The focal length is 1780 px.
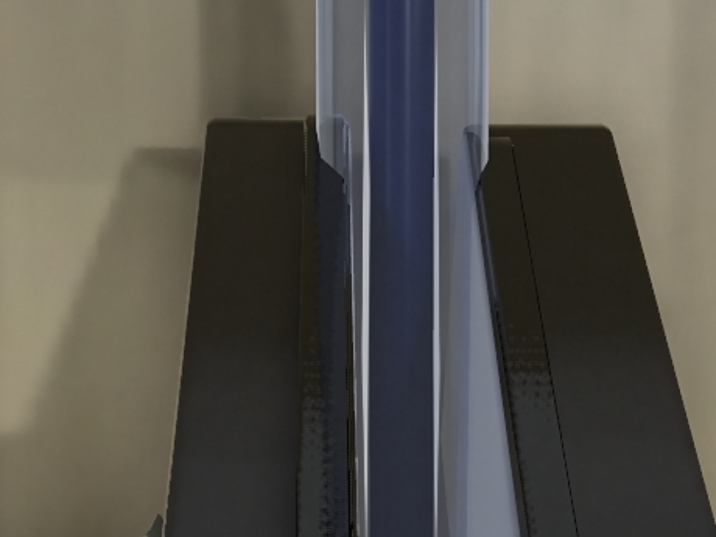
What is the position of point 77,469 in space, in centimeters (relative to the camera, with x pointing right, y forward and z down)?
(-1.7, 11.0, 1.2)

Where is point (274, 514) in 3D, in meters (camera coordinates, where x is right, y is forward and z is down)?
(-0.003, 0.062, 0.009)

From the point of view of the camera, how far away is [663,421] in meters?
0.07

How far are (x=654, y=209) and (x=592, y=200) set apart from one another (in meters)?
0.03

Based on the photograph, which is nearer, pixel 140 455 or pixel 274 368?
pixel 274 368

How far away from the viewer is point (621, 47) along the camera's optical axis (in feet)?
0.35

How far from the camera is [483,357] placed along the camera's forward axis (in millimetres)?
73

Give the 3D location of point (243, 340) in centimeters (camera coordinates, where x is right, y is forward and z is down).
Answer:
(-0.4, 7.0, 0.3)

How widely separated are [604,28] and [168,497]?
0.174 ft

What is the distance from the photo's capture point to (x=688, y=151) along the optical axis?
0.11 m

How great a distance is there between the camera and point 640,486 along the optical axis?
64mm

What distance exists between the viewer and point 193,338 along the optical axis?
70 mm

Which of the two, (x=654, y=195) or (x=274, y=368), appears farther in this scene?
(x=654, y=195)

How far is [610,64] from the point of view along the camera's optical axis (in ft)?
0.35

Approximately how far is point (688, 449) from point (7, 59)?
0.182 ft

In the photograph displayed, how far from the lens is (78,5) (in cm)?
10.5

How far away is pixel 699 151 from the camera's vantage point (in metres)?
0.11

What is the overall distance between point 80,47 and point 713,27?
1.49 inches
